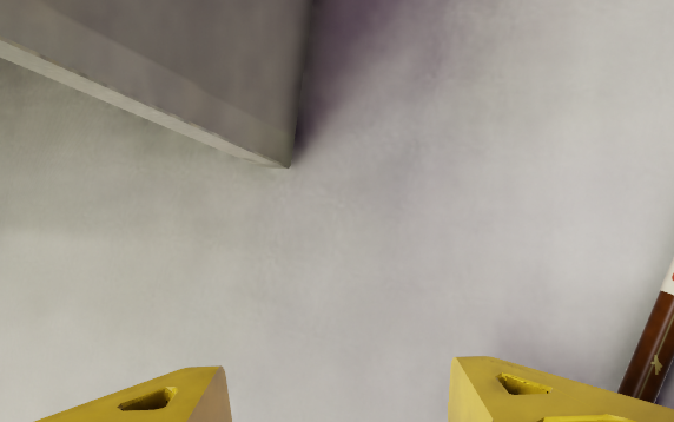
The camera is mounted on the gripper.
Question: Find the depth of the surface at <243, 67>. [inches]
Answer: Around 7.7 inches.

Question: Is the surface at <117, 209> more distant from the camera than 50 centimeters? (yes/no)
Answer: no

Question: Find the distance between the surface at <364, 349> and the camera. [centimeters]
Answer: Close to 19.9 centimeters.

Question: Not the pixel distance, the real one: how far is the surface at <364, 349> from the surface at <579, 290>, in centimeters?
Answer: Estimated: 6.3 centimeters.

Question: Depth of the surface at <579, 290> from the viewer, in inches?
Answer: Roughly 6.9 inches.

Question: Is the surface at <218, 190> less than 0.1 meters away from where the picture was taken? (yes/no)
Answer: no

